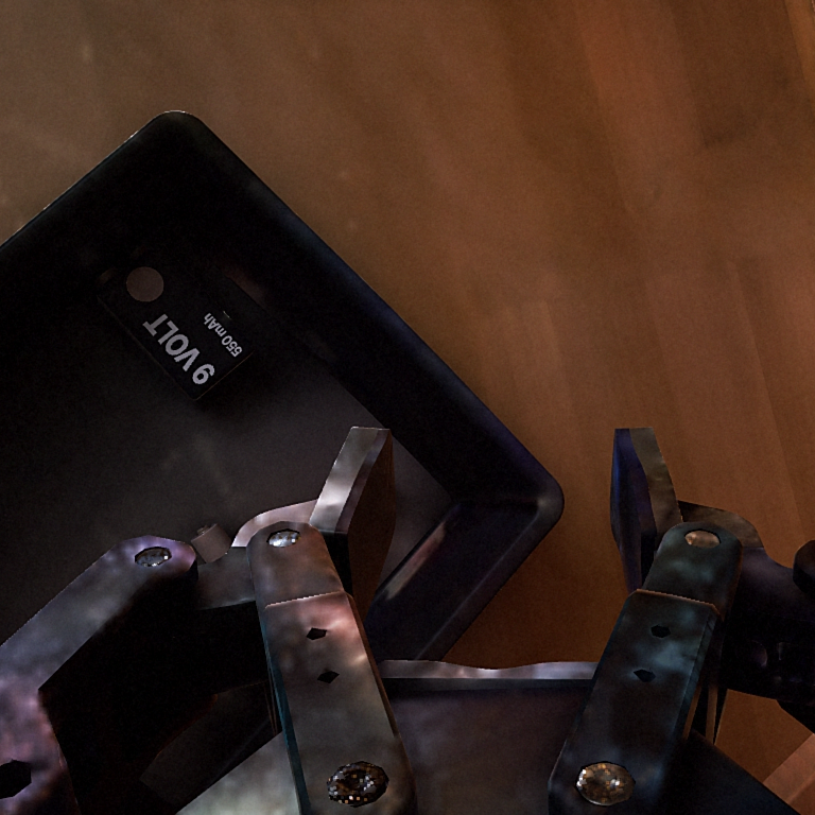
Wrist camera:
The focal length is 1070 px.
Q: Which way must you shift to be aligned with point [81, 316]: left or right? Reply in plain English.
A: Left, judging by the image.
Q: Advance the TCP 0.3 m along its approach direction: would it remain short of point [81, 316]? Answer yes or no.
A: No
Q: Give the lateral move that would center the gripper on the block battery seen at [188, 318]. (Unit: meters) Reply in plain English.
A: For the block battery seen at [188, 318]: 0.102 m to the left.
Q: Right or left: which way to slide the gripper toward point [278, 230]? Reply in plain English.
A: That's left.
Q: What's the remaining forward stroke to the block battery seen at [188, 318] (meters)? Reply in plain English.
A: Roughly 0.133 m ahead of the tips.
